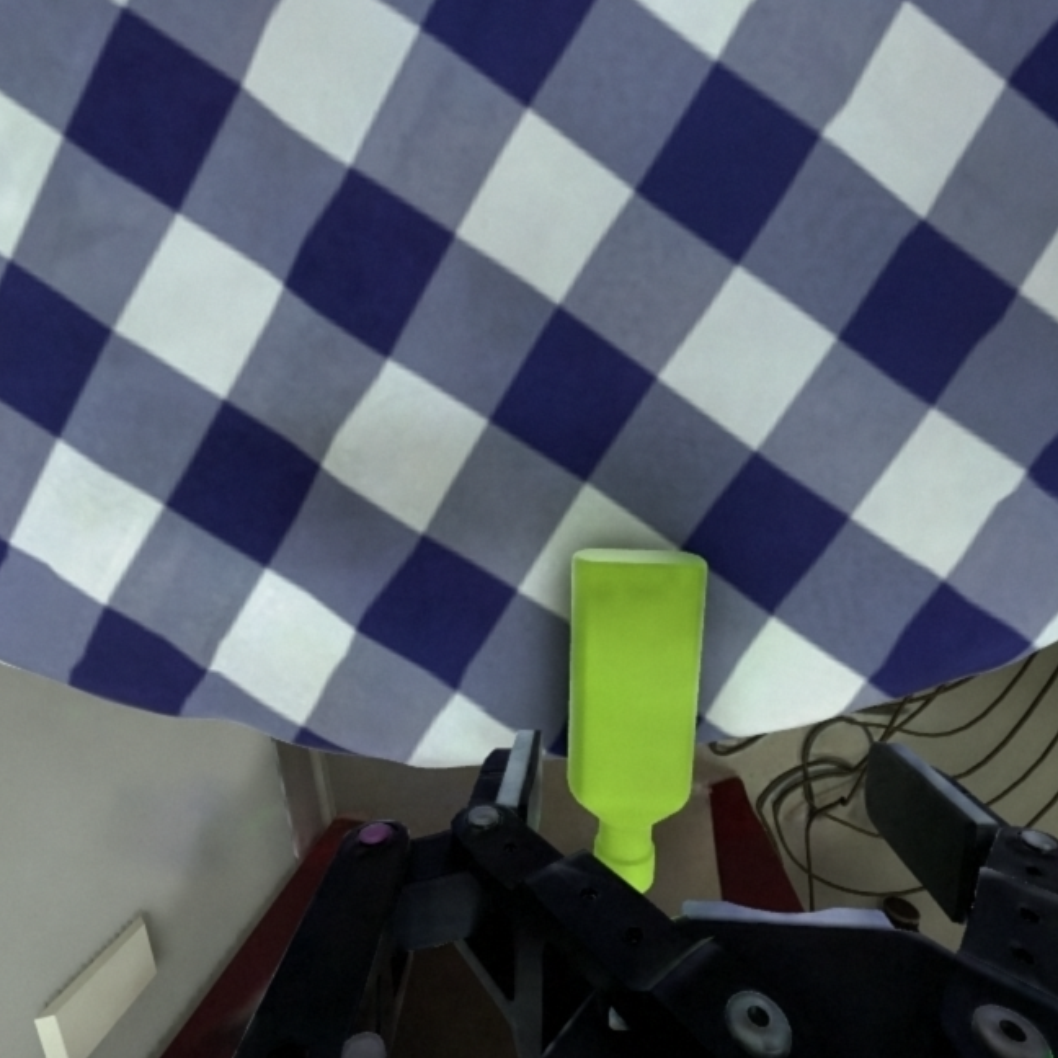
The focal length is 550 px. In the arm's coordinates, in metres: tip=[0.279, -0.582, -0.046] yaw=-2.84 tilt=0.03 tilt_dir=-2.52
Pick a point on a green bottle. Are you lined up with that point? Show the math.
Green bottle: at (622, 773)
Spot straight below the gripper: (685, 724)
Gap right in the picture ≈ -0.019 m
Gap up in the picture ≈ -0.017 m
Picture right, in the arm's axes = (cos(yaw), sin(yaw)) = (cos(-2.84), sin(-2.84)) = (-0.955, -0.297)
Picture up, in the arm's axes = (-sin(yaw), cos(yaw)) = (0.297, -0.955)
Move = gap right × picture right + gap up × picture up = -0.019 × (-0.955, -0.297) + (-0.017) × (0.297, -0.955) = (0.013, 0.022) m
Goal = tip + move = (0.279, -0.582) + (0.013, 0.022) = (0.292, -0.560) m
Distance to move = √(0.013² + 0.022²) = 0.026 m
Lined up (within 0.02 m)? 0.026 ≥ 0.02, so no
